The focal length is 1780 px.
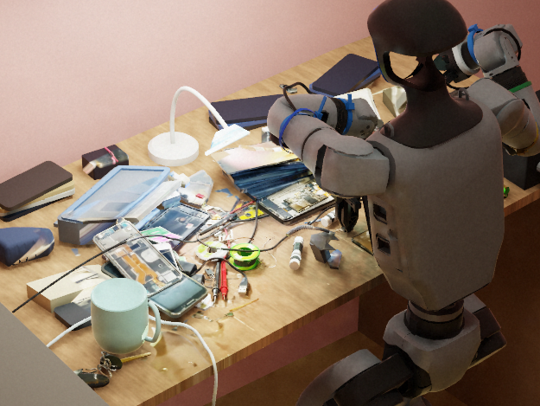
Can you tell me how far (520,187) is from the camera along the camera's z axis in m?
3.062

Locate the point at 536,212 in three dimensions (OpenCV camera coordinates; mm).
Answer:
(500, 18, 3339)

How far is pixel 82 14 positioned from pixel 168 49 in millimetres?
218

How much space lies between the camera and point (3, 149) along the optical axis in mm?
3063

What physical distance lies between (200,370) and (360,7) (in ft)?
3.492

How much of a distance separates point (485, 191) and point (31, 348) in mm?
1674

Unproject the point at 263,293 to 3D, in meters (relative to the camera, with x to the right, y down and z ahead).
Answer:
(-0.011, 0.144, 2.810)

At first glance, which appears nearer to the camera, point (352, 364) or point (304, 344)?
point (352, 364)

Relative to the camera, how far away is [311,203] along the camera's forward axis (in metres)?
3.001

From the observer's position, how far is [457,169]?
2.575 m

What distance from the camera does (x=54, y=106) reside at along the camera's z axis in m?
3.090

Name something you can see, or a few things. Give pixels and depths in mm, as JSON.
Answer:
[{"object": "dark blue pouch", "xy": [12, 239], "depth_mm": 2850}, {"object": "dark grey phone", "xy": [174, 301], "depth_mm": 2755}, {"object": "light green mug", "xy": [109, 301], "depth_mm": 2709}, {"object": "desk lamp", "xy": [166, 145], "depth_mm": 3132}, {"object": "blue-grey box", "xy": [121, 199], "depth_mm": 2937}]

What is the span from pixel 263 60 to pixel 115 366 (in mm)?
909

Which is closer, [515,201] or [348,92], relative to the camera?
[515,201]

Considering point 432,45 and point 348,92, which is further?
point 348,92

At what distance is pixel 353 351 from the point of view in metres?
3.871

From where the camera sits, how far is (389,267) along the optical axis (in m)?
2.663

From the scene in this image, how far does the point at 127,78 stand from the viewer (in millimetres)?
3166
